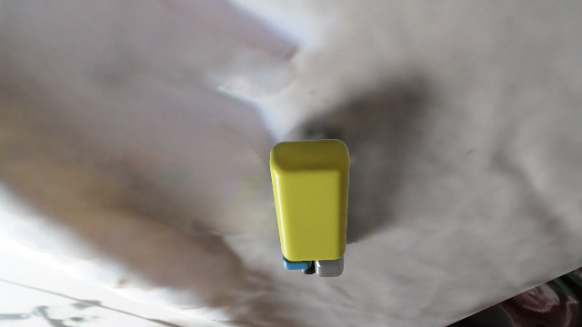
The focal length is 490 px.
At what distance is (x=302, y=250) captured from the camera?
15.4 cm

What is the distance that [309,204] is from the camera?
0.136 m

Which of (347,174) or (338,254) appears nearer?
(347,174)

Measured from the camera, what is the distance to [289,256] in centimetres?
15.7

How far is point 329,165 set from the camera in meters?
0.125

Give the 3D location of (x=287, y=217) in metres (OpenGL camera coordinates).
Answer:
(-0.001, -0.015, -0.141)

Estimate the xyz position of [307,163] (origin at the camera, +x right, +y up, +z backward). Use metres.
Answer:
(0.004, 0.000, -0.125)

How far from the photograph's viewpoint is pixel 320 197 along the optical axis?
0.134 metres

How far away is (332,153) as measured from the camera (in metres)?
0.126

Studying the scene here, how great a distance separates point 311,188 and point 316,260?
0.138ft

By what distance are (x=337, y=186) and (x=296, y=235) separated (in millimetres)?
26

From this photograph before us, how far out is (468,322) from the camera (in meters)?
0.499

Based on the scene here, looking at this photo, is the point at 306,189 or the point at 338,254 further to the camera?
the point at 338,254

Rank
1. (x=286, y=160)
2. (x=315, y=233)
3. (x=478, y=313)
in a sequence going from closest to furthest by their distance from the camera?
1. (x=286, y=160)
2. (x=315, y=233)
3. (x=478, y=313)

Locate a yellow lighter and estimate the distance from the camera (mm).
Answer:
[323, 199], 134 mm

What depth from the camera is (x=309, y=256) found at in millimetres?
157
